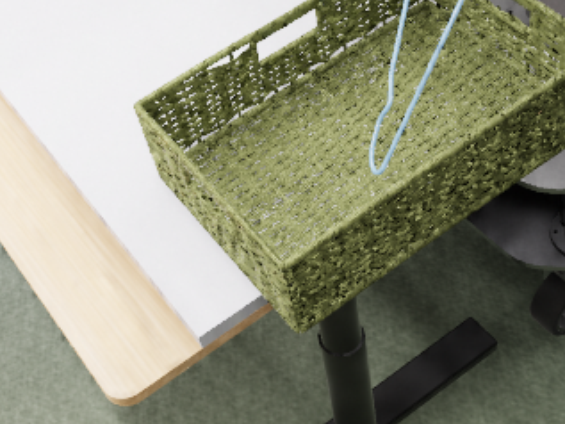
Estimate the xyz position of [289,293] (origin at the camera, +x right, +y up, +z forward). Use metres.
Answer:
(0.006, -0.072, 0.962)

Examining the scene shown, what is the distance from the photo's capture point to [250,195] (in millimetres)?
1115

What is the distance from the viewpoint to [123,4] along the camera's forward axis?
132.1cm

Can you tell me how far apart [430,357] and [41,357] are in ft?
2.087

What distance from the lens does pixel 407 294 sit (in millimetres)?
1754

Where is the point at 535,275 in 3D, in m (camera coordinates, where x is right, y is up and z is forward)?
(0.400, -0.099, 1.748)

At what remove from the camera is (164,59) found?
125.5 centimetres

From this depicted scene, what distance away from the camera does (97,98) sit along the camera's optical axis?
123.2 centimetres

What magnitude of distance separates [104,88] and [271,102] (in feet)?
0.684

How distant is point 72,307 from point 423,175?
390mm

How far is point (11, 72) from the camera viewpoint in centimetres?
127.6

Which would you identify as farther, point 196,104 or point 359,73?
point 359,73

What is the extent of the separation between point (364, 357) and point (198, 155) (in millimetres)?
397

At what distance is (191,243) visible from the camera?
1.097 metres

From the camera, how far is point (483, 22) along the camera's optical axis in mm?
1162

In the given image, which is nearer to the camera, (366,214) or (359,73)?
(366,214)
